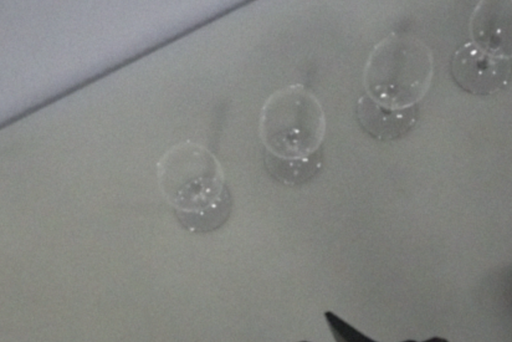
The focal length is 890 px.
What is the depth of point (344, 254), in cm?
85.0
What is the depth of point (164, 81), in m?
0.918
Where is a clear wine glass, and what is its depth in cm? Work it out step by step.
Position in the image: (405, 65)
Opposite edges: (364, 71), (422, 96)
Span in pixels = sqrt((422 - 364)**2 + (96 - 71)**2) = 63 px
Actual span ~ 5.3 cm
Depth = focal length * actual span / span in pixels = 890 * 5.3 / 63 = 74.9 cm
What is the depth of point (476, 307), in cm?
81.9
